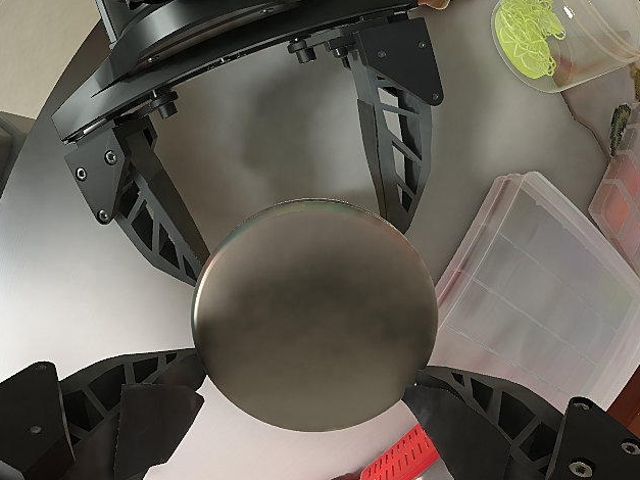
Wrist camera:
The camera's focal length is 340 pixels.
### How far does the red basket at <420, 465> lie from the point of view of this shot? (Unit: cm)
approximately 16.8 centimetres

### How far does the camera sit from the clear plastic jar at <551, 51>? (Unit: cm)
approximately 14.5 centimetres

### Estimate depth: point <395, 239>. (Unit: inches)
approximately 3.9 inches

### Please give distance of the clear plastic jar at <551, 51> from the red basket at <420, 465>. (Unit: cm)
approximately 25.9 centimetres

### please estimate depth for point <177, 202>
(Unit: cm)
approximately 13.2 centimetres

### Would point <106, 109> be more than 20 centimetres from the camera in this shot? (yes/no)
no

